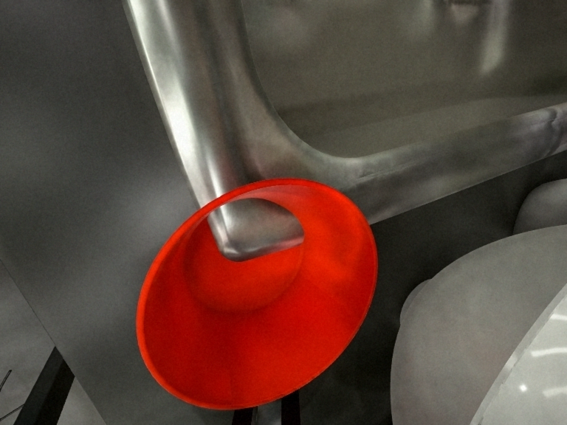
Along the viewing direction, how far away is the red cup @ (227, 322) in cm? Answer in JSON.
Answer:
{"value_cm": 11.0}
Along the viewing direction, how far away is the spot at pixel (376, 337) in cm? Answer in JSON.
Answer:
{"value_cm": 16.9}
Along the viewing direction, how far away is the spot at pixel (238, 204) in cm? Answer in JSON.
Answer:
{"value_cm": 10.1}
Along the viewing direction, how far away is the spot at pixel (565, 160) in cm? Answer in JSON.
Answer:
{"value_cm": 21.2}
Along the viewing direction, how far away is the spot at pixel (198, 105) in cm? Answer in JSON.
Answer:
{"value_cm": 8.6}
